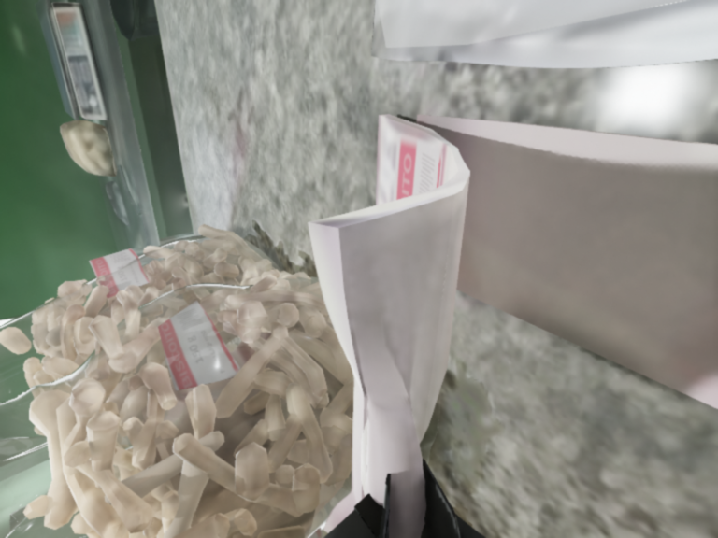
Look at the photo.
[request] What depth would a depth sensor at the camera report for the spot at pixel 100,331?
[reply] 23.1 cm
[request] What depth would a depth sensor at the camera report for the spot at pixel 486,176?
[reply] 21.1 cm
[request] What depth would a depth sensor at the camera report for the spot at pixel 395,147?
[reply] 24.2 cm
[request] What depth would a depth sensor at the camera report for the spot at pixel 308,314?
[reply] 27.6 cm
[request] What depth would a depth sensor at the camera report for the spot at pixel 495,43?
[reply] 18.9 cm
[request] What depth would a depth sensor at the camera report for the spot at pixel 587,282?
[reply] 18.6 cm
[request] In this picture, how far from the camera is the spot at pixel 616,328?
[reply] 18.2 cm
